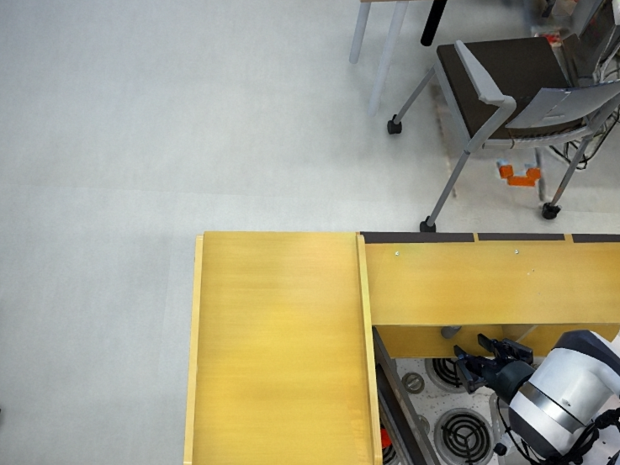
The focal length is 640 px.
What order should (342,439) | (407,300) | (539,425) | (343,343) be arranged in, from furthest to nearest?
(407,300) → (343,343) → (342,439) → (539,425)

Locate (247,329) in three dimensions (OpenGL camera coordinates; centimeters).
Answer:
(-9.7, -15.1, -99.5)

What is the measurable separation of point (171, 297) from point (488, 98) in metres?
1.148

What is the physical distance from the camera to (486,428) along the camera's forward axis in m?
1.391

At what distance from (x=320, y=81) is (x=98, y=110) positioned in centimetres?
86.3

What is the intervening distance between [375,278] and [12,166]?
5.465ft

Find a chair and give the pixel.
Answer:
[485,100]

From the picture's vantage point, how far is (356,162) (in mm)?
2392

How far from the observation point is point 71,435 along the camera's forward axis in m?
1.842

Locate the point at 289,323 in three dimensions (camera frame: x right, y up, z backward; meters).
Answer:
(-0.032, -0.144, -1.008)

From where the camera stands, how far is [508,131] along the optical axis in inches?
75.66

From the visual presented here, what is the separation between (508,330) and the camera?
1.218 m

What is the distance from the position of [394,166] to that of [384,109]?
10.74 inches

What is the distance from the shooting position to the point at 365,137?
2.452 m

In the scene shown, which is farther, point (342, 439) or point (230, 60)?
point (230, 60)

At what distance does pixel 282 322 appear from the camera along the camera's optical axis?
100.7cm

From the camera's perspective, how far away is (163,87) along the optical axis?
2475 mm

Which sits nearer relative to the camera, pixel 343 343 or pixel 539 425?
pixel 539 425
